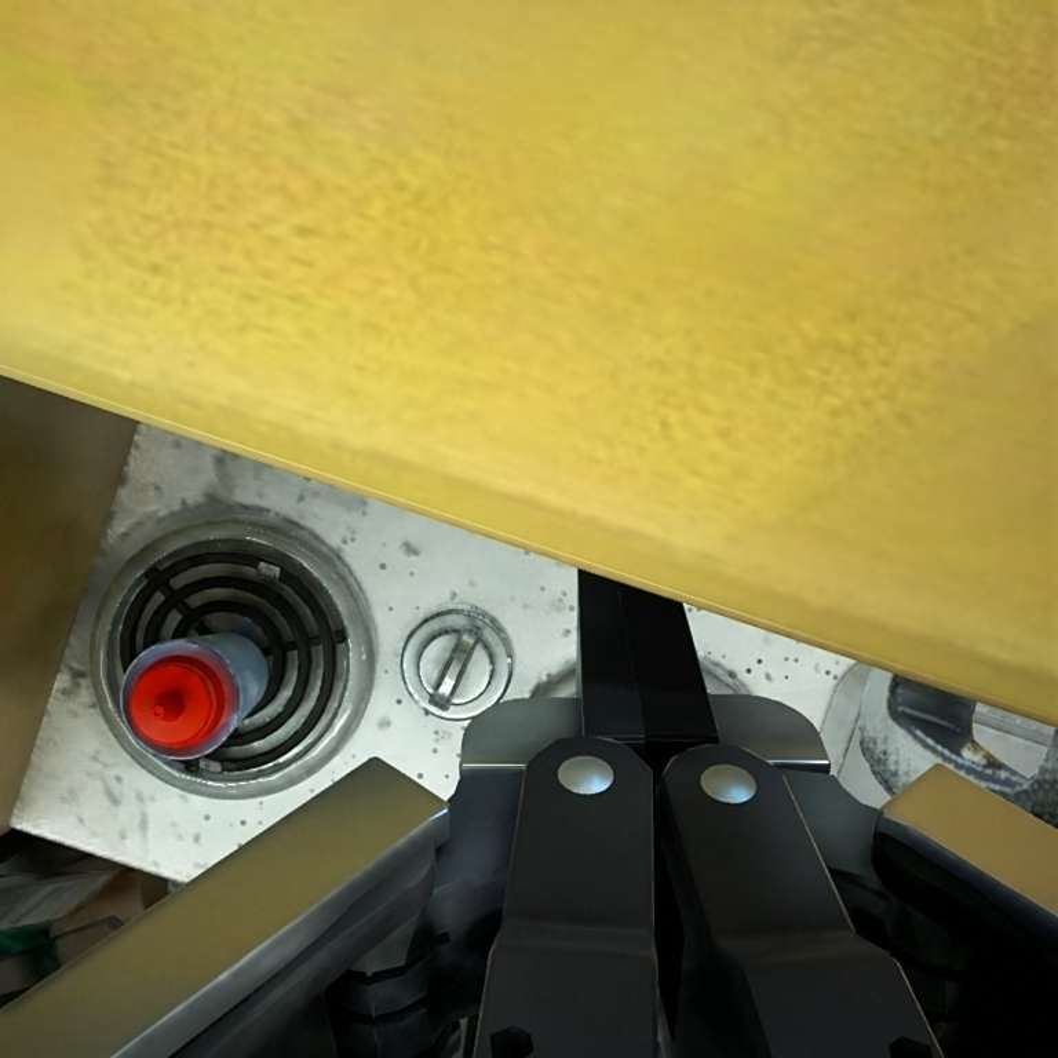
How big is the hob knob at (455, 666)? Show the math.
Actual size: about 3.5 cm
Edge pixels: (420, 680), (491, 653)
Apparent size = sqrt((491 - 420)^2 + (680 - 653)^2) = 76 px
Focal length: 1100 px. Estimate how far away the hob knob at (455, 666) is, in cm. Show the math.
Depth = focal length * actual size / apparent size = 1100 * 3.5 / 76 = 50.7 cm
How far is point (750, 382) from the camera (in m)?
0.099
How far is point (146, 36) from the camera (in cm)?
9.9
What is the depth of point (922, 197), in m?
0.099
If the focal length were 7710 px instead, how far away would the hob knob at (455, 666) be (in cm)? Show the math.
Depth = focal length * actual size / apparent size = 7710 * 3.5 / 76 = 355.1 cm
